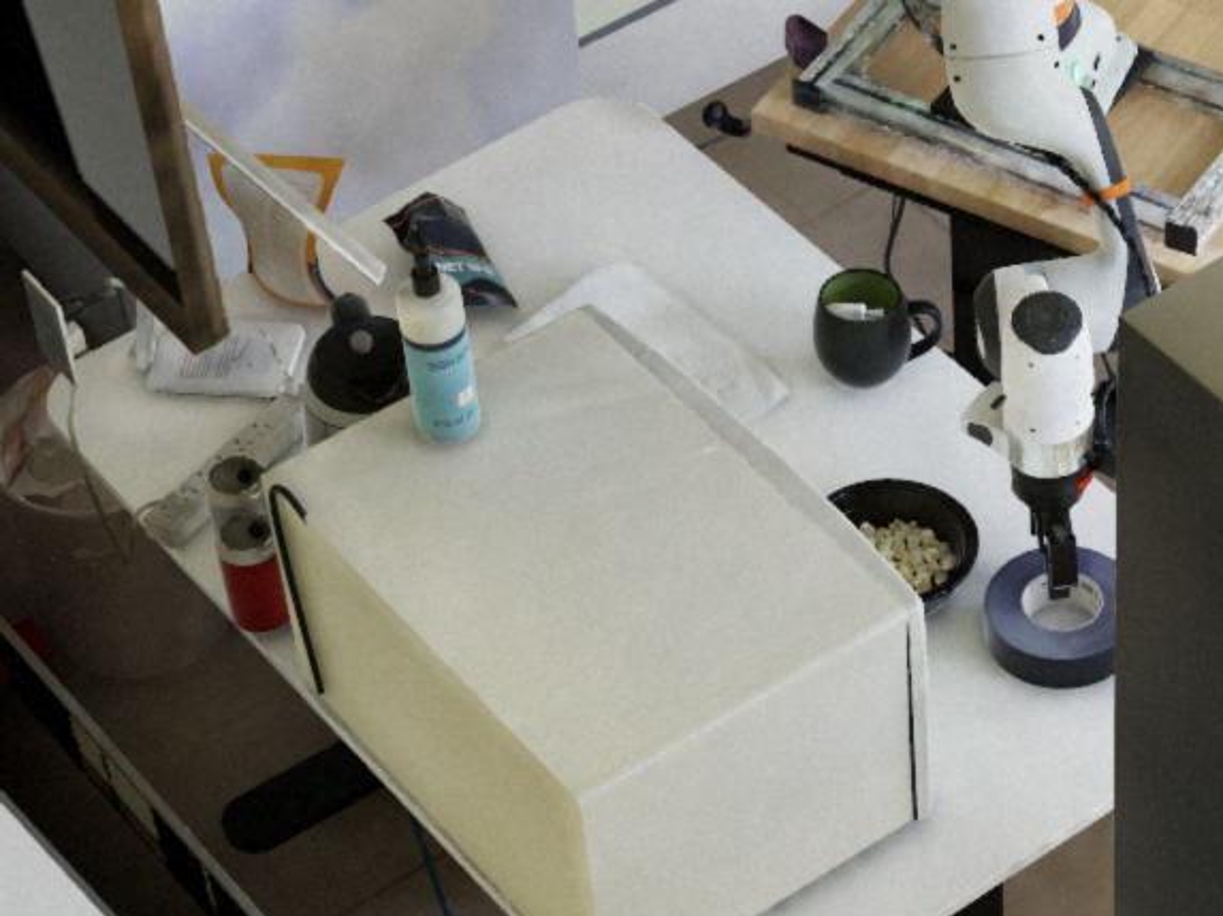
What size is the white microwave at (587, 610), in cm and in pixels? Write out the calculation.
True span ≈ 60.6 cm
Opposite edges: (396, 403), (827, 871)
Span in the image = √((827 - 396)² + (871 - 403)²) = 636 px
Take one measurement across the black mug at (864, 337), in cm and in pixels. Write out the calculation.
True span ≈ 12.2 cm
Opposite edges: (836, 381), (898, 285)
Span in the image = √((898 - 836)² + (381 - 285)²) = 114 px
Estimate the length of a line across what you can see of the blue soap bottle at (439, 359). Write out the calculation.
True span ≈ 6.1 cm
Opposite edges: (406, 365), (471, 354)
Span in the image = √((471 - 406)² + (365 - 354)²) = 66 px
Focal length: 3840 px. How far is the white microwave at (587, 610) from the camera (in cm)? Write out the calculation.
Depth = focal length × true span / span in the image = 3840 × 60.6 / 636 = 365.9 cm
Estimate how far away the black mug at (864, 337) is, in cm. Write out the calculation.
Depth = focal length × true span / span in the image = 3840 × 12.2 / 114 = 410.9 cm
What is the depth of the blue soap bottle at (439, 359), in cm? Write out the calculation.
Depth = focal length × true span / span in the image = 3840 × 6.1 / 66 = 354.9 cm
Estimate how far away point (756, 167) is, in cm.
551.9
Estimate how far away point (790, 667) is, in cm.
342.0
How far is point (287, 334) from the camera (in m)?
4.197
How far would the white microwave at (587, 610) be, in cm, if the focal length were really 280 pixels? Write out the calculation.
Depth = focal length × true span / span in the image = 280 × 60.6 / 636 = 26.7 cm
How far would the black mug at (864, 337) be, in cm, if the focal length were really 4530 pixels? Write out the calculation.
Depth = focal length × true span / span in the image = 4530 × 12.2 / 114 = 484.8 cm
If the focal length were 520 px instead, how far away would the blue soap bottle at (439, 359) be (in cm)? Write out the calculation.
Depth = focal length × true span / span in the image = 520 × 6.1 / 66 = 48.1 cm
